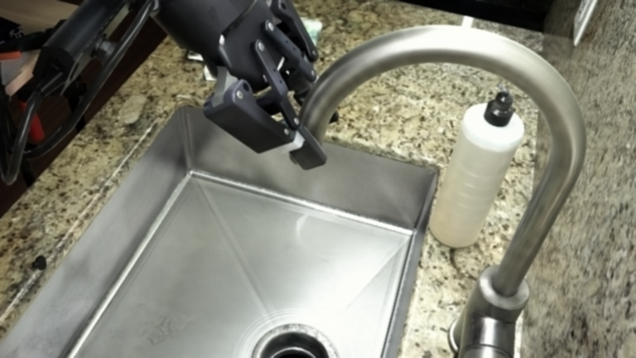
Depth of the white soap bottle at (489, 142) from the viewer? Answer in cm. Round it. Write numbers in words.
Fifty-seven centimetres.
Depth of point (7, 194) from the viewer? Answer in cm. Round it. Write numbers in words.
One hundred eighty-two centimetres.
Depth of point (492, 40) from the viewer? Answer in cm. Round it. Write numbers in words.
Thirty-six centimetres.
